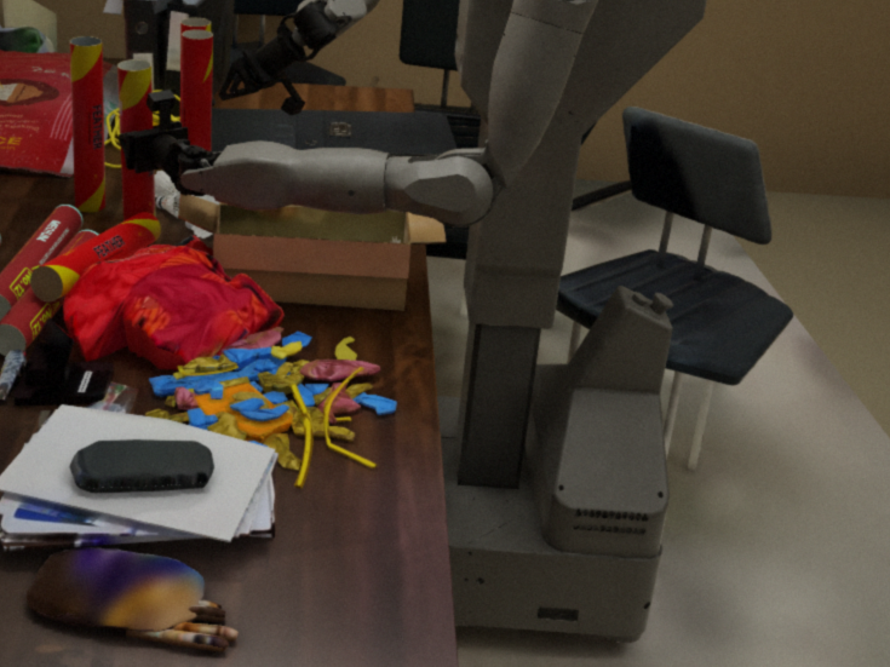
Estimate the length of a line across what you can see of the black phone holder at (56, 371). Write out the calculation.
True size ~ 12.9 cm
Edge pixels: (27, 359), (106, 393)
Apparent size = sqrt((106 - 27)**2 + (393 - 359)**2) = 86 px
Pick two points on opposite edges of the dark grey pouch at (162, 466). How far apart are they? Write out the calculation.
True size ~ 18.3 cm
Edge pixels: (69, 466), (214, 466)
Apparent size = 214 - 69 = 145 px
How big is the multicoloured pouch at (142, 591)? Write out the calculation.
True size ~ 19.6 cm
Edge pixels: (34, 582), (202, 597)
Apparent size = sqrt((202 - 34)**2 + (597 - 582)**2) = 169 px
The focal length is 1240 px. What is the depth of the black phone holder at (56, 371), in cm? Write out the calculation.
Distance = focal length * true size / apparent size = 1240 * 12.9 / 86 = 186.0 cm
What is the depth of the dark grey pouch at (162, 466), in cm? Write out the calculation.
Distance = focal length * true size / apparent size = 1240 * 18.3 / 145 = 156.5 cm
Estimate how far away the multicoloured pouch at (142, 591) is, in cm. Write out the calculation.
Distance = focal length * true size / apparent size = 1240 * 19.6 / 169 = 143.8 cm
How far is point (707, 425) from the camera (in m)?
3.133
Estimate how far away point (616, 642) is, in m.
2.443
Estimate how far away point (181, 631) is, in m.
1.388
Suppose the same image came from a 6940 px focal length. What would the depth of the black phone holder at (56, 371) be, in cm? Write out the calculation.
Distance = focal length * true size / apparent size = 6940 * 12.9 / 86 = 1041.0 cm
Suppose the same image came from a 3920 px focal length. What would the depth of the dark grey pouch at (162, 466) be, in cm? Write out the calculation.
Distance = focal length * true size / apparent size = 3920 * 18.3 / 145 = 494.7 cm
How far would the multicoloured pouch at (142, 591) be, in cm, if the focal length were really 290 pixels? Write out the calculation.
Distance = focal length * true size / apparent size = 290 * 19.6 / 169 = 33.6 cm
